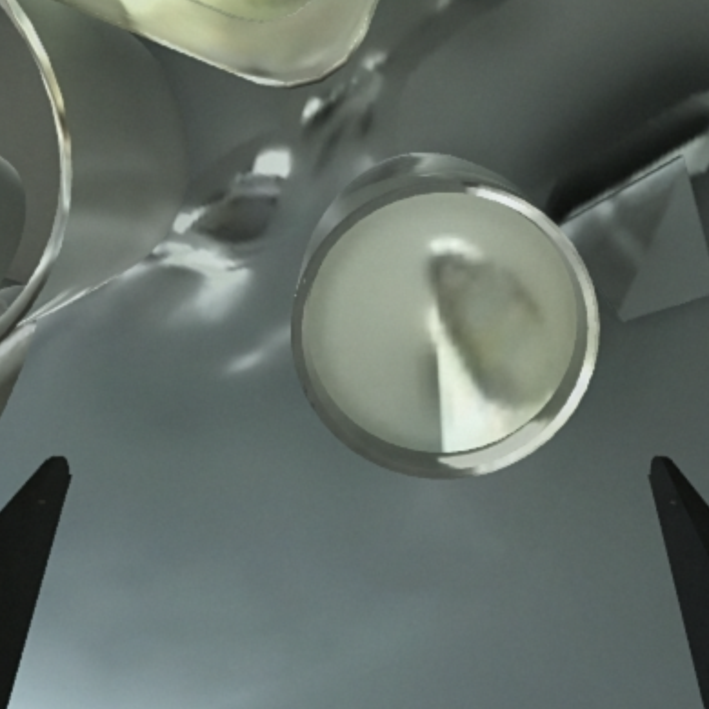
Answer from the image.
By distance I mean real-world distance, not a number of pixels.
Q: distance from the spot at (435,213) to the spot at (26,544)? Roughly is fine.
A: about 13 cm
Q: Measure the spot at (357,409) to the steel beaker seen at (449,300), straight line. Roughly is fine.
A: about 4 cm
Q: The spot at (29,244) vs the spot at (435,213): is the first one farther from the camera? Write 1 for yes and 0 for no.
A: 1
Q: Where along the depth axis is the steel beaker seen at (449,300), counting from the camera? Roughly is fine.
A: about 20 cm
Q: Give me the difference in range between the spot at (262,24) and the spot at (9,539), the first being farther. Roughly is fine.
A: about 8 cm
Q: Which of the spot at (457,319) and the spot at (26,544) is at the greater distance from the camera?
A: the spot at (457,319)
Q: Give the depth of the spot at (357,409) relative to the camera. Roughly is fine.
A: about 21 cm
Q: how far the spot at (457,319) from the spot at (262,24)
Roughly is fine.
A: about 10 cm
